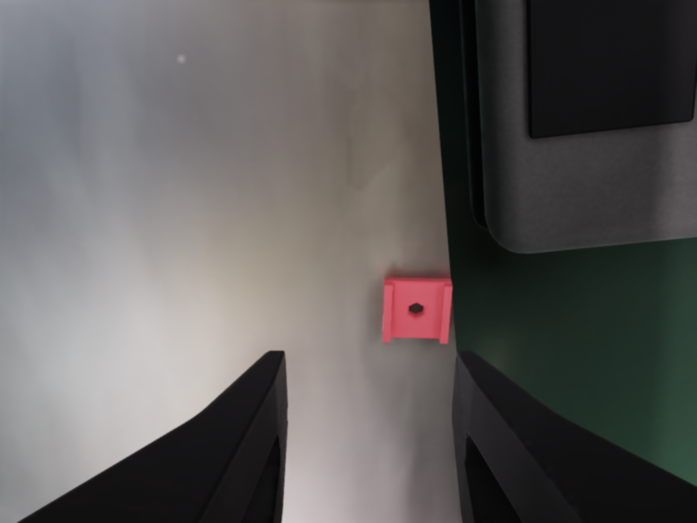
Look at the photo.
The camera is separated from the small red clip located at <396, 295> by 6.1 inches.
In camera coordinates, the spot at <395, 319> has a depth of 6.2 inches.
The distance of the small red clip located at <396, 295> from the spot at <160, 372> is about 2.2 inches.
Going straight from the spot at <12, 16> to the spot at <408, 37> covers 2.7 inches.
